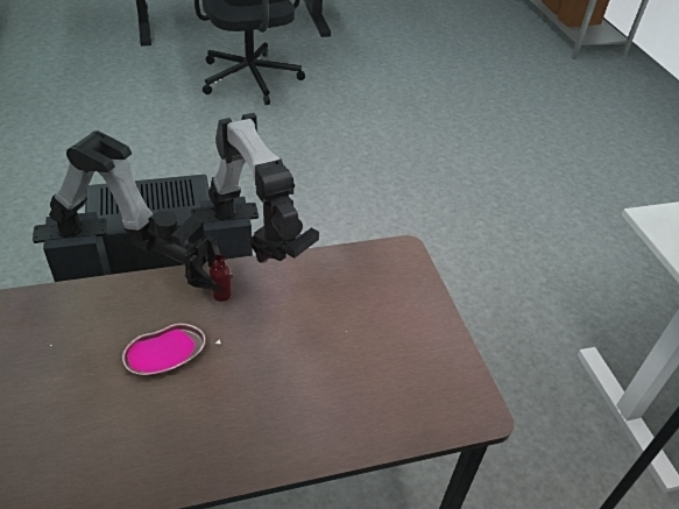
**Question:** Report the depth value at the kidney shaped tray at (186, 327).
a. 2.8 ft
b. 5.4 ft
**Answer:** b

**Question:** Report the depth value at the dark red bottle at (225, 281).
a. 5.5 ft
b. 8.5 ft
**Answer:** a

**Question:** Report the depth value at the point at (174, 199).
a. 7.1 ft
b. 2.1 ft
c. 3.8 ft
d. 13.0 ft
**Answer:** a

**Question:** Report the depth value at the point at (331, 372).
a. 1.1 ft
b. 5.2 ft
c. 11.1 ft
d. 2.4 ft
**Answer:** b

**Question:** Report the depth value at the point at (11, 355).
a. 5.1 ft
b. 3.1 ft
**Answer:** a

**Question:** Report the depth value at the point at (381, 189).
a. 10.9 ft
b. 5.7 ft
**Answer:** a

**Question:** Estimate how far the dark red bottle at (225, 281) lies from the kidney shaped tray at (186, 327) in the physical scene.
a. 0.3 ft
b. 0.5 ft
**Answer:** b

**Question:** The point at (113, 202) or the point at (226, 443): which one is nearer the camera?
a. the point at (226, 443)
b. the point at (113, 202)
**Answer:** a

